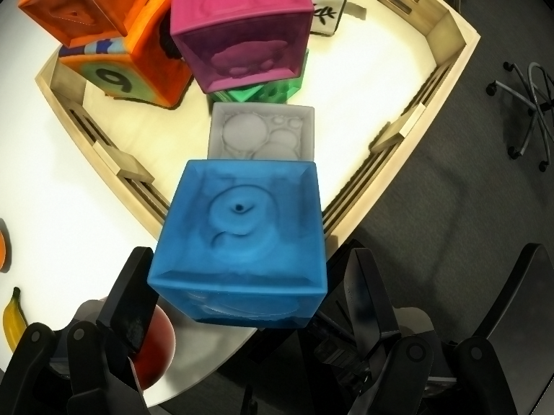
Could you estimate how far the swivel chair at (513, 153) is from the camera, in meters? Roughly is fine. 0.90 m
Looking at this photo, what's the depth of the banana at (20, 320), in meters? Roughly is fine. 0.16 m
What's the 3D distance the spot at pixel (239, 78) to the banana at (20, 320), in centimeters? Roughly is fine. 36 cm
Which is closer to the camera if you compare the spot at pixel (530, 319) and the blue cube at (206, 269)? The blue cube at (206, 269)
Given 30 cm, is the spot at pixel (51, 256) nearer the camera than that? Yes
